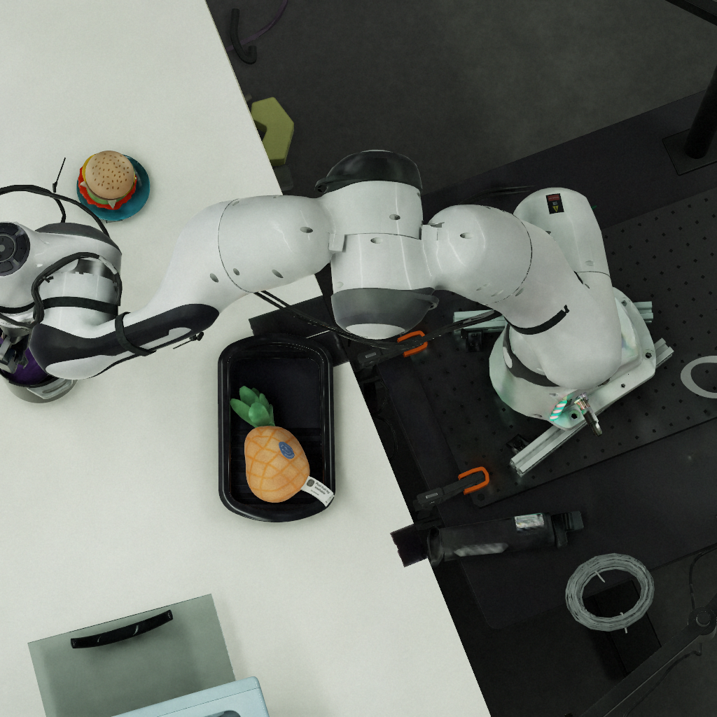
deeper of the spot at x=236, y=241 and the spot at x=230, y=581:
the spot at x=230, y=581
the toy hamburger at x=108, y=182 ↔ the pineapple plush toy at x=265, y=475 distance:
0.46 metres
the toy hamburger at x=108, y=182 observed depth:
3.83 metres
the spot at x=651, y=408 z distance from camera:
3.87 metres
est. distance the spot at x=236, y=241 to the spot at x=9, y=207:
0.72 metres
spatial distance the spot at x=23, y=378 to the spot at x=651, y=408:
0.85 metres
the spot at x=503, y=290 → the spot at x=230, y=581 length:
0.65 metres
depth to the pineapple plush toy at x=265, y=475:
3.71 metres
